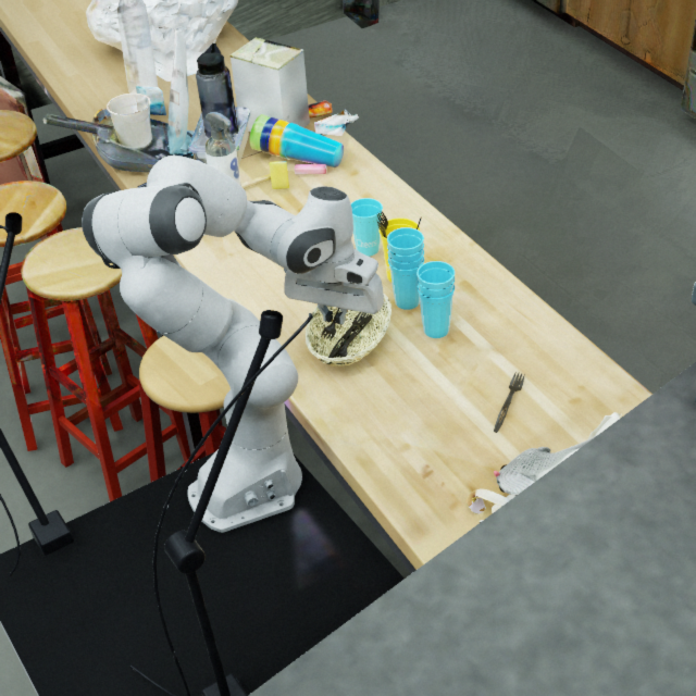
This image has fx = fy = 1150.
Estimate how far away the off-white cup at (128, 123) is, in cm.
306.7
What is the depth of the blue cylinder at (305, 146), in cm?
288.4
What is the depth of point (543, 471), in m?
1.944
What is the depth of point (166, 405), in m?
2.579
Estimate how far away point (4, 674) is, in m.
2.969
